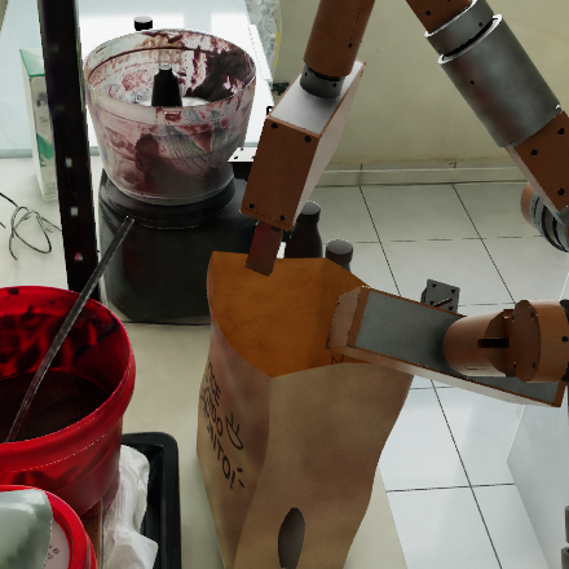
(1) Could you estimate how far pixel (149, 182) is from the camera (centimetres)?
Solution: About 105.3 centimeters from the camera.
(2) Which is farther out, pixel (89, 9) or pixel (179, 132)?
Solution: Pixel (89, 9).
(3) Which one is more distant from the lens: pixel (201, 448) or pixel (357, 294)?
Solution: The more distant is pixel (201, 448).
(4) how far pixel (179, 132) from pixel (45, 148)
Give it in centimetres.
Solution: roughly 40.6 centimeters
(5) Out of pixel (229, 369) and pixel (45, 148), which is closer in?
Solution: Pixel (229, 369) is closer to the camera.
